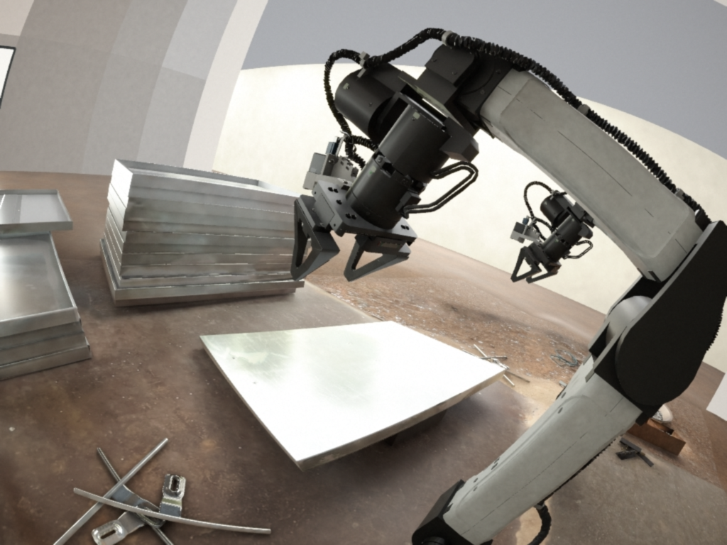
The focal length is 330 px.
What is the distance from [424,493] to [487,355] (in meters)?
0.747

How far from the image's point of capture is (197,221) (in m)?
0.779

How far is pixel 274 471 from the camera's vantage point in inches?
16.60

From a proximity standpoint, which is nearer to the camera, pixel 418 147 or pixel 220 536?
pixel 418 147

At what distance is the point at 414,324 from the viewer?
121.9cm

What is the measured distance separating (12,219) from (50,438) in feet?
2.800

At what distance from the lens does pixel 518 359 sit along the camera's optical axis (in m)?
1.142

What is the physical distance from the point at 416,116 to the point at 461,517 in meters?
0.349

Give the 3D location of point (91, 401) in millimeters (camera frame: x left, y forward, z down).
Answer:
(459, 390, 218)

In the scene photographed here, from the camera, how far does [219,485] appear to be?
363 mm

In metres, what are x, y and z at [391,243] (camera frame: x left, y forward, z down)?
(-0.027, 0.313, -0.028)

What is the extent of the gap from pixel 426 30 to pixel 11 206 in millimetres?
1440

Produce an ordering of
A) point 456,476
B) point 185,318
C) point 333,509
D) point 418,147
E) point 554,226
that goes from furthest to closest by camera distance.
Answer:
point 185,318 → point 554,226 → point 456,476 → point 333,509 → point 418,147

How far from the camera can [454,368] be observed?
74.6 centimetres

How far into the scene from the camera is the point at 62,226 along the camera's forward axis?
0.702 meters

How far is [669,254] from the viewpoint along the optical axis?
0.144 meters

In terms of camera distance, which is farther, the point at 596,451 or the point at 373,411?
the point at 373,411
